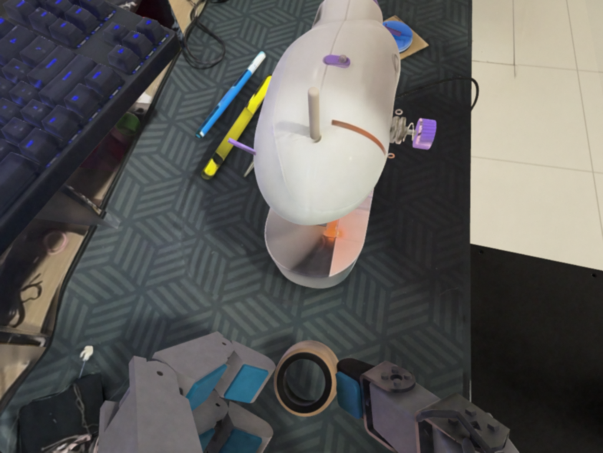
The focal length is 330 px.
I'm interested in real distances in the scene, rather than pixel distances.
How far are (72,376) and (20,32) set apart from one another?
30.2 centimetres

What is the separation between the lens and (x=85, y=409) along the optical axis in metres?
0.295

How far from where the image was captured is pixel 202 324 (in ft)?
1.068

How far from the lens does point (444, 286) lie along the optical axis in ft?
1.070

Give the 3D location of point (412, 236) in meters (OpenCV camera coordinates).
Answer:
(0.118, 0.010, 0.348)

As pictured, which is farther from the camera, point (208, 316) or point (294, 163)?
point (208, 316)

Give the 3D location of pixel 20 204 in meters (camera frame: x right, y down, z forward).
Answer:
(-0.198, -0.015, 0.232)

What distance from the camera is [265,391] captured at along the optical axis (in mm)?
299

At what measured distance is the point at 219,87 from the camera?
446 millimetres

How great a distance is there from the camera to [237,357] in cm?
19.0

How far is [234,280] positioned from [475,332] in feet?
1.746

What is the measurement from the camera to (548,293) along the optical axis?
66.5 cm

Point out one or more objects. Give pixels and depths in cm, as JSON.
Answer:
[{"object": "white sewing machine", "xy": [339, 69], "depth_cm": 19.4}, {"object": "long yellow bar", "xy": [235, 134], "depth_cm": 40.8}, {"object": "cable", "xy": [206, 29], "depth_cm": 48.3}, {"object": "tan tube", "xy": [305, 351], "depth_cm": 19.4}, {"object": "blue pen", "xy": [244, 75], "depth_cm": 43.7}]

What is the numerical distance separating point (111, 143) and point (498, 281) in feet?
2.386

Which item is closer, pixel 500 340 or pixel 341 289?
pixel 341 289

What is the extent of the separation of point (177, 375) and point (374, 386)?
9.8 cm

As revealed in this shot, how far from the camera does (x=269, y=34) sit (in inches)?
18.94

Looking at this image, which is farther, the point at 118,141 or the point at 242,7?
the point at 242,7
